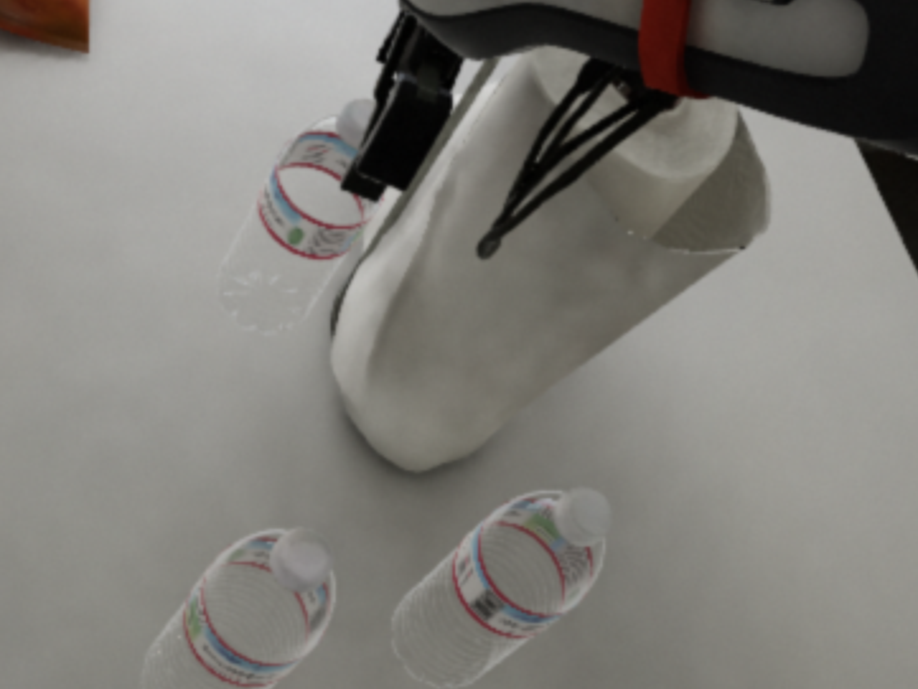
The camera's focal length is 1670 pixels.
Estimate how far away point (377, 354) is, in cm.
99.0
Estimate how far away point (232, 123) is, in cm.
112.2
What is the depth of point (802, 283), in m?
1.219
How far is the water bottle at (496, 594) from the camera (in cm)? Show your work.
Physical span ~ 6.0 cm
Edge pixels: (456, 549), (533, 635)
Span in the image = sqrt((533 - 456)**2 + (635 - 549)**2) = 115 px
Distance from the camera = focal length * physical span / span in the image = 1670 * 6.0 / 115 = 87.1 cm
